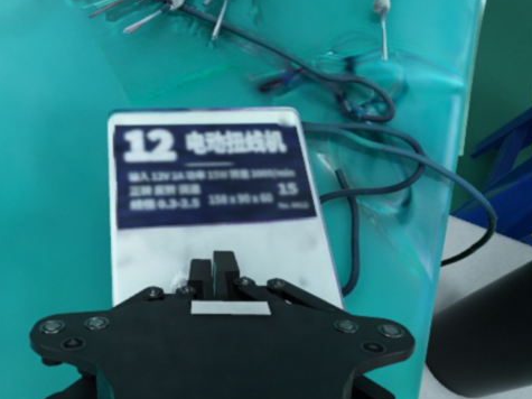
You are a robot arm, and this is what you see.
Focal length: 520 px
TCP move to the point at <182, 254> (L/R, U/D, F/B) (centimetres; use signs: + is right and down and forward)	(-1.1, -0.1, 1.3)
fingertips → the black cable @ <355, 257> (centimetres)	11.8
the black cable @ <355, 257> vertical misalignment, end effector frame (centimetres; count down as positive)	2.6
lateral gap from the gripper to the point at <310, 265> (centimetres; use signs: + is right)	4.1
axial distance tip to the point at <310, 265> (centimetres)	1.6
